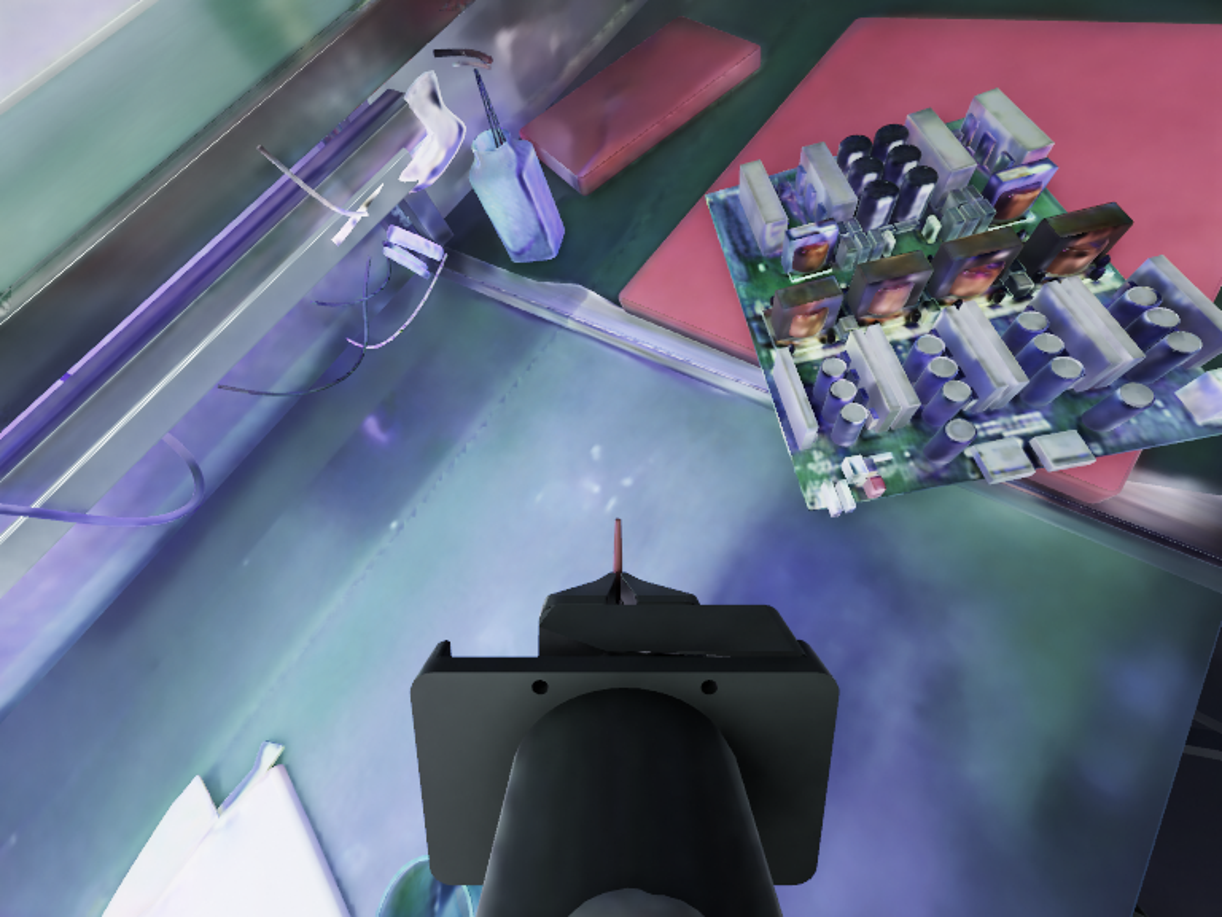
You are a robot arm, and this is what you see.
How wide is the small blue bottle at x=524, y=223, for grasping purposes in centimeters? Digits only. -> 7.5
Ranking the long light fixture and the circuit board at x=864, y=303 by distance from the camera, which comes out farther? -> circuit board
